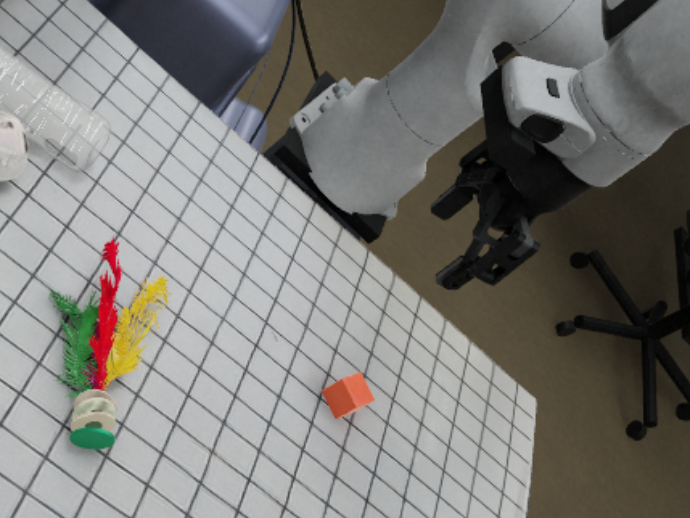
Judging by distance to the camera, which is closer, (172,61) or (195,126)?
(195,126)

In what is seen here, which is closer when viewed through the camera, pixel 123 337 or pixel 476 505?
pixel 123 337

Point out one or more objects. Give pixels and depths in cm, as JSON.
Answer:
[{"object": "feathered toy", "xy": [95, 404], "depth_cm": 87.6}, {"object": "clear plastic bottle", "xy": [44, 119], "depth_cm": 98.3}]

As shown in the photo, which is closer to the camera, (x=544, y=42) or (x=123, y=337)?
(x=123, y=337)

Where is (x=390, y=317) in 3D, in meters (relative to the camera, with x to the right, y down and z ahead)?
(0.055, 0.073, 1.295)

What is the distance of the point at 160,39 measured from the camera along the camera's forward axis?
4.523 feet

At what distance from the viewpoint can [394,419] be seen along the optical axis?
3.947 feet

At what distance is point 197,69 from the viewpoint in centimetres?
140.0

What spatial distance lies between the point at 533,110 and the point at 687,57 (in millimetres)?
113

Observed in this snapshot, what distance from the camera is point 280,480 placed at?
3.374ft

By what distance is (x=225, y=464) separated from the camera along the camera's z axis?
988mm

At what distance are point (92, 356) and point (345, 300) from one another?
39.5 cm

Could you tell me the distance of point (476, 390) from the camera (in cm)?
134.9

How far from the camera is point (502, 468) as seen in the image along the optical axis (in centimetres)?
130.2

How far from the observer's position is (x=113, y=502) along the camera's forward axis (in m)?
0.876

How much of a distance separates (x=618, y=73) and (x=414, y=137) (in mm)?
449

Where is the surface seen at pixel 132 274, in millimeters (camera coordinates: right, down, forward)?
(-212, 15, 1027)

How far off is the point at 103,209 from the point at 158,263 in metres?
0.077
